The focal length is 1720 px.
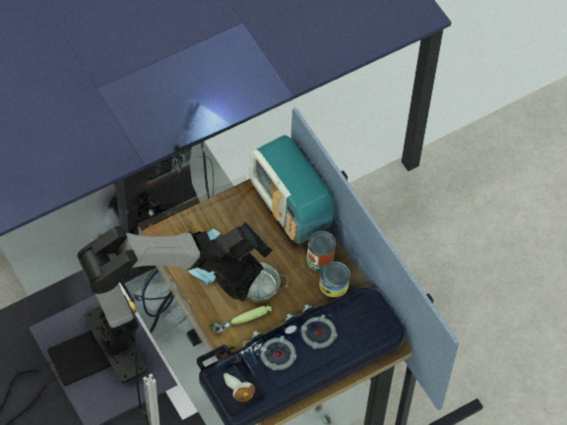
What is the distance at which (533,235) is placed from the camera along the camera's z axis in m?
4.96

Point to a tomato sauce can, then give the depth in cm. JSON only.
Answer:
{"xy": [322, 253], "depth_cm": 404.8}

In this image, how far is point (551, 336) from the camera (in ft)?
15.75

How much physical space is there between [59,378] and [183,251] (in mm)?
488

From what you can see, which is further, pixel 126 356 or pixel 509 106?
pixel 509 106

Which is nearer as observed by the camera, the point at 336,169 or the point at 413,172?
the point at 336,169

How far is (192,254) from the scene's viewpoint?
146.31 inches

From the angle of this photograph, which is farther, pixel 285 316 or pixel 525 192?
pixel 525 192

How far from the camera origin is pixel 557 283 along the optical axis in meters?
4.88

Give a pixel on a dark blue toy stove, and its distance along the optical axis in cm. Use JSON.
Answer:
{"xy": [285, 356], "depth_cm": 394.2}

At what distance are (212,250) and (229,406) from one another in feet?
1.29

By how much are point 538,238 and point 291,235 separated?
1.09 meters

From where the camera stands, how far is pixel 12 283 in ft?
15.88

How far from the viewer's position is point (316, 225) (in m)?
4.09

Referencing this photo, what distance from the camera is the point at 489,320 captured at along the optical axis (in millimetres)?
4821

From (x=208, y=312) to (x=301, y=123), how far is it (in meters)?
0.50

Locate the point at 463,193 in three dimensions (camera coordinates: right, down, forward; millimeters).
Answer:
(524, -56, 5027)

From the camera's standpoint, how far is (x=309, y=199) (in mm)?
4031

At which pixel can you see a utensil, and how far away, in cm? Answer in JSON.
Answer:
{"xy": [221, 326], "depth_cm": 403.1}

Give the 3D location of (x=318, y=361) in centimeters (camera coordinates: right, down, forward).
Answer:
(8.0, 34.1, 394.1)

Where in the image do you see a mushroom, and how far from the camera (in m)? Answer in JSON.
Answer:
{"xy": [234, 384], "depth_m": 3.912}
